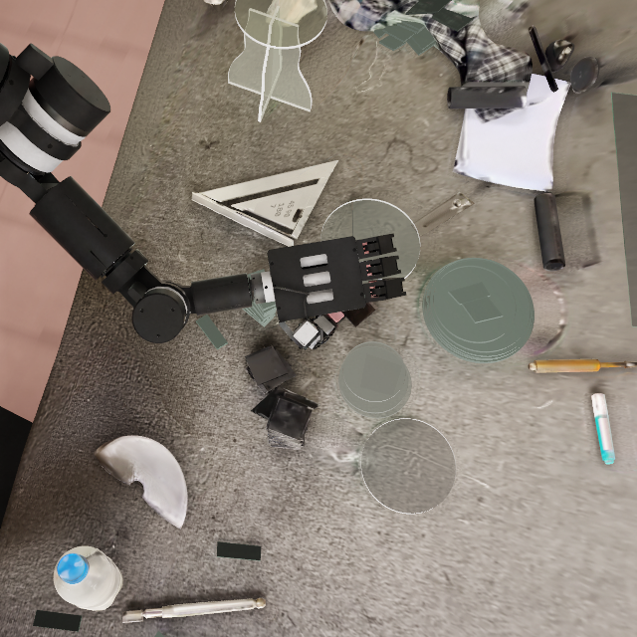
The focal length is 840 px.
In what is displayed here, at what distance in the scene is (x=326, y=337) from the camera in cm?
130.6

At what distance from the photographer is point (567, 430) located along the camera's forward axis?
1.326 m

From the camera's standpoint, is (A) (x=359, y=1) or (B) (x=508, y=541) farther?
(A) (x=359, y=1)

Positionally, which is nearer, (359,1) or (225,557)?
(225,557)

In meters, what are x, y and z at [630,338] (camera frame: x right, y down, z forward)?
(0.521, 0.034, 1.398)

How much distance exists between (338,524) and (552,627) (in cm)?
34.0

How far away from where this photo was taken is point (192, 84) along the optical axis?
1520mm

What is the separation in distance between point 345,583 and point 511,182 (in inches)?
29.57

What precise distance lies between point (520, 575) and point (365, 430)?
310 mm

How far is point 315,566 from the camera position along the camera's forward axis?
3.972 ft

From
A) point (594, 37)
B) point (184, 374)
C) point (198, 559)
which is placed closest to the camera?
point (198, 559)

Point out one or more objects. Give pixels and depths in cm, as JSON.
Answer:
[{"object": "triangular speed square", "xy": [276, 208], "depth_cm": 142.3}, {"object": "transparent round-topped stand", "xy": [275, 28], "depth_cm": 132.4}, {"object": "white paper sheets", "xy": [501, 154], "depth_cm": 151.3}, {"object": "slender rod", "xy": [177, 608], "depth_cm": 115.7}, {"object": "round glass disc", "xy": [396, 457], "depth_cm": 128.1}, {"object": "large disc", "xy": [449, 316], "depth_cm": 133.9}]

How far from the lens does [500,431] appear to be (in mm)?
1315

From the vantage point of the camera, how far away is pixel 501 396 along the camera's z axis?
1338 mm

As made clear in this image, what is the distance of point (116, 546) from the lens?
1.197 m

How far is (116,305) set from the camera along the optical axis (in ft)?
4.398

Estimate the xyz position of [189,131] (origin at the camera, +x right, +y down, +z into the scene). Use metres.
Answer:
(-0.228, -0.330, 1.479)

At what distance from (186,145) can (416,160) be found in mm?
408
